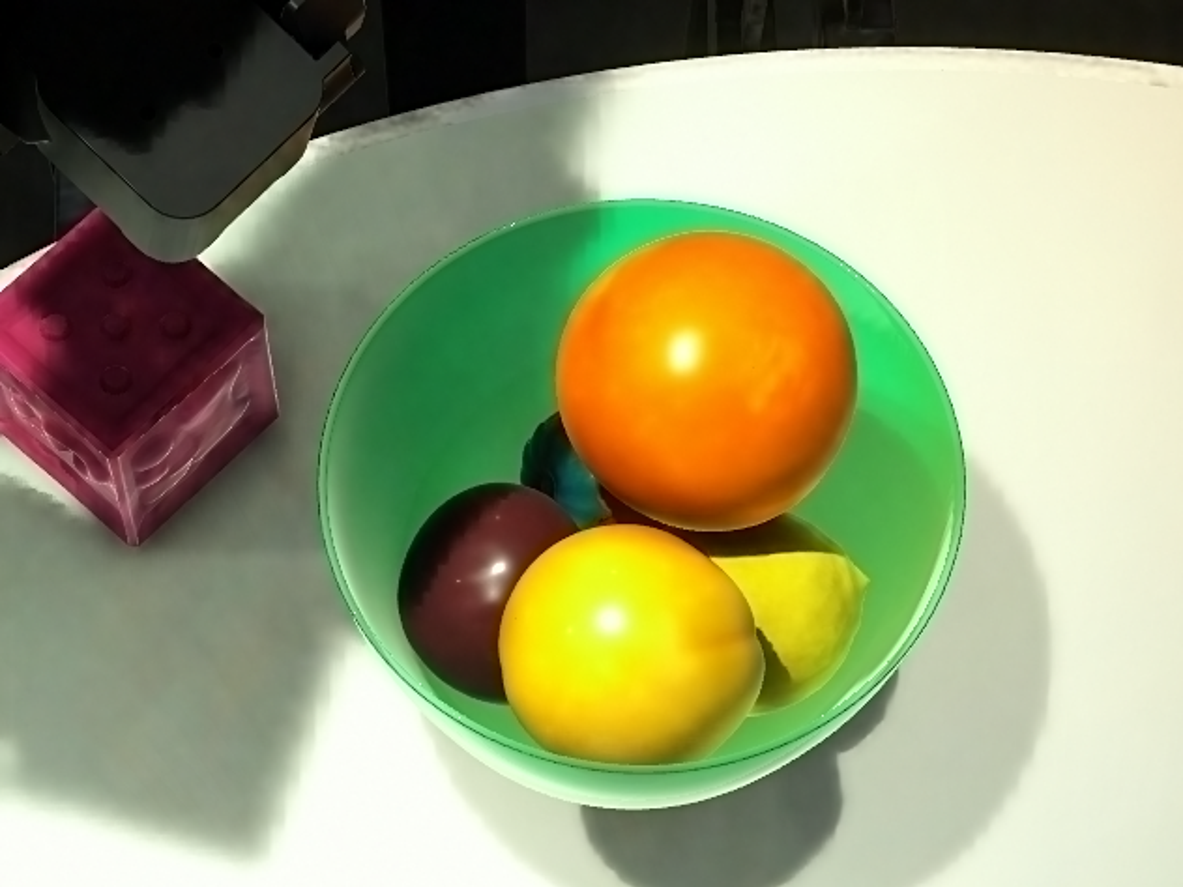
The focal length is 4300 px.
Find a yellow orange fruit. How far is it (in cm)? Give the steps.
Location: (641, 672)
Edge pixels: (497, 644), (759, 644)
Size in pixels = 759 - 497 = 262 px
Actual size ≈ 6.1 cm
Depth = focal length * actual size / size in pixels = 4300 * 6.1 / 262 = 100.1 cm
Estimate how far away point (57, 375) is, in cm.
105.3
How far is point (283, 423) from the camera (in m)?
1.106
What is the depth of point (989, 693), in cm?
107.8
